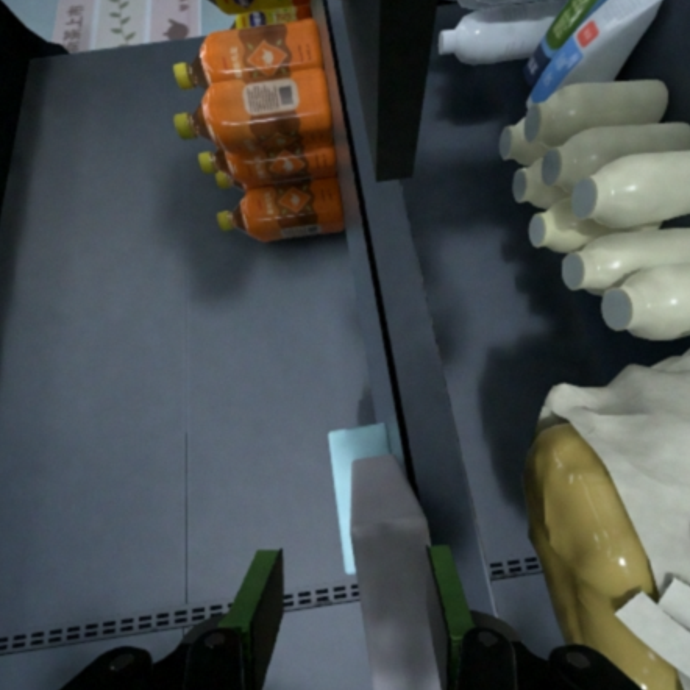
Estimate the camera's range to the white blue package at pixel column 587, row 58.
17.9in
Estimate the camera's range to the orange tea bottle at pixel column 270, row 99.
20.3in
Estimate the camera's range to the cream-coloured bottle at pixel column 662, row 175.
13.2in
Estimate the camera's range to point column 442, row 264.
26.8in
